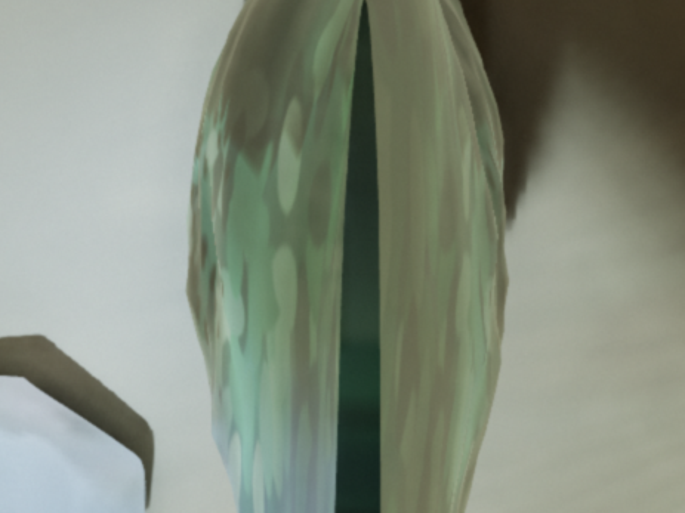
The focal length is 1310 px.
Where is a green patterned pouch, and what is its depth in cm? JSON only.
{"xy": [314, 219], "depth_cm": 14.4}
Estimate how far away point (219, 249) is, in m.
0.200
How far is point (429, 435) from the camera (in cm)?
13.3
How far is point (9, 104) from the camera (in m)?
0.288
